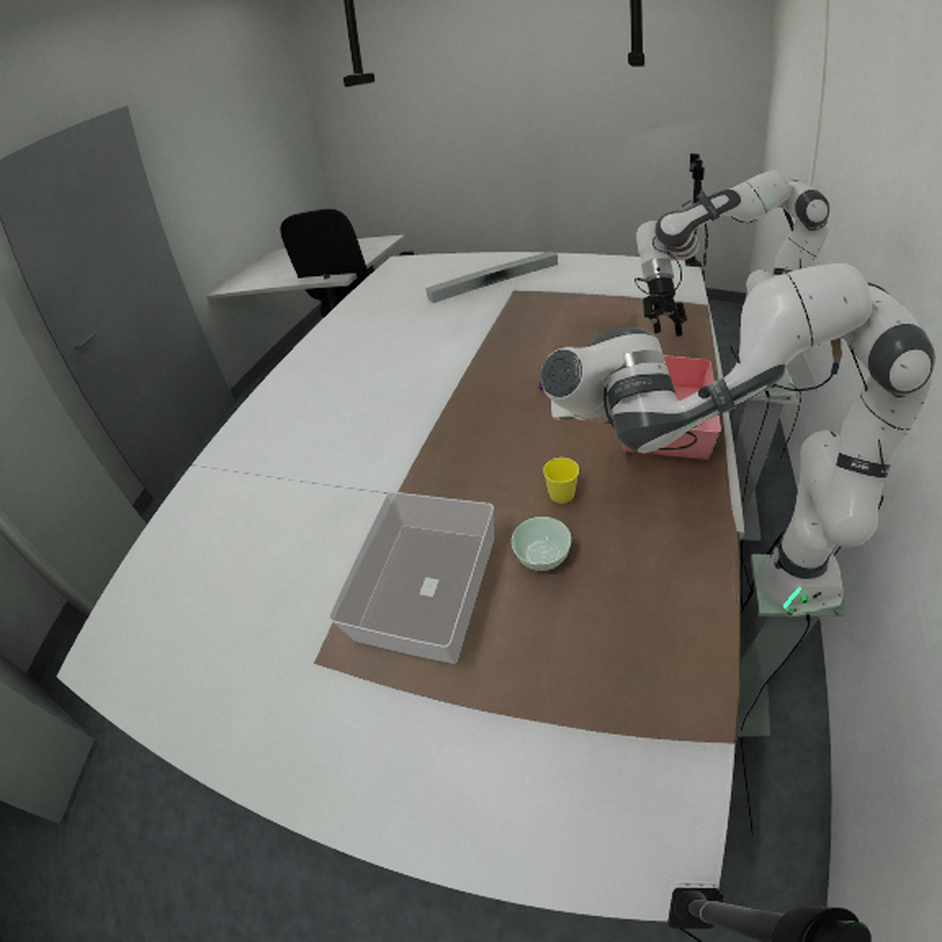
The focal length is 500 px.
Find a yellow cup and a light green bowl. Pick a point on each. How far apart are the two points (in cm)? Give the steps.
Yellow cup: at (561, 493), depth: about 108.0 cm
Light green bowl: at (533, 551), depth: about 101.5 cm
Difference in the image plane: about 13.4 cm
Depth difference = 108.0 - 101.5 = 6.5 cm
Straight-line distance = sqrt(difference in the image plane^2 + depth difference^2) = sqrt(13.4^2 + 6.5^2) = 14.9 cm
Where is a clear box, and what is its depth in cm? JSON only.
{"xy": [424, 576], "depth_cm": 98.7}
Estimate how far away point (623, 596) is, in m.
0.94
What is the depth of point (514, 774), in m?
0.70
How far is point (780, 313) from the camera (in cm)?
56.7
